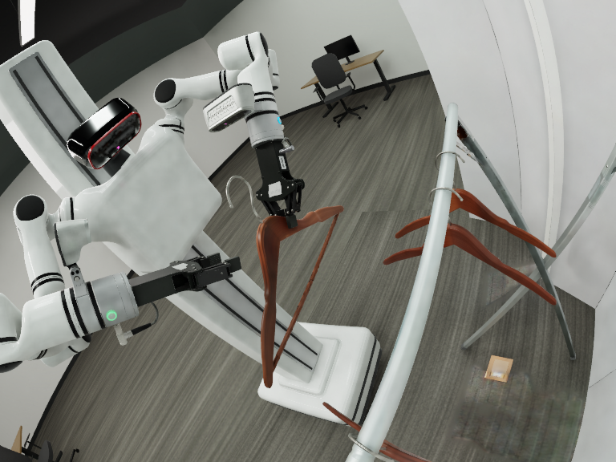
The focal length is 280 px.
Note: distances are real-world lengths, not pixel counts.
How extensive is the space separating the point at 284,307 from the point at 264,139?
6.167ft

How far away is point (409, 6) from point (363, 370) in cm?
175.7

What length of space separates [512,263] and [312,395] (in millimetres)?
1364

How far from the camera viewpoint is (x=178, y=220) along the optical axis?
59.0cm

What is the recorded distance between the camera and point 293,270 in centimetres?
240.9

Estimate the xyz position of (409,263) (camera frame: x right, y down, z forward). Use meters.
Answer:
(0.695, 0.222, 1.826)

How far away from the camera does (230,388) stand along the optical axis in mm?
1802

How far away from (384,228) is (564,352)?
1595 millimetres

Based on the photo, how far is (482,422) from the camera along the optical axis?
2.992 ft

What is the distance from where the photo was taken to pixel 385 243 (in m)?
2.08

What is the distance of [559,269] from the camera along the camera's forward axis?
1.03 m

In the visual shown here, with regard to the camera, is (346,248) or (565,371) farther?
(346,248)

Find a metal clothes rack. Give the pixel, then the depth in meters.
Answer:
(407,336), 0.263 meters

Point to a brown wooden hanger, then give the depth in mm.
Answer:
[269, 252], 420 mm

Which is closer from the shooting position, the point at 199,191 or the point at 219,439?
the point at 199,191

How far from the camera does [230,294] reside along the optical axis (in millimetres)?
903

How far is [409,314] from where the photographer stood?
0.28m

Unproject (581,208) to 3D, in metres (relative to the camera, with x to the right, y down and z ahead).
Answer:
(0.701, -0.059, 0.472)

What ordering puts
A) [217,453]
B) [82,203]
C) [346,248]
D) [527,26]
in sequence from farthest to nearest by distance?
[346,248]
[217,453]
[527,26]
[82,203]
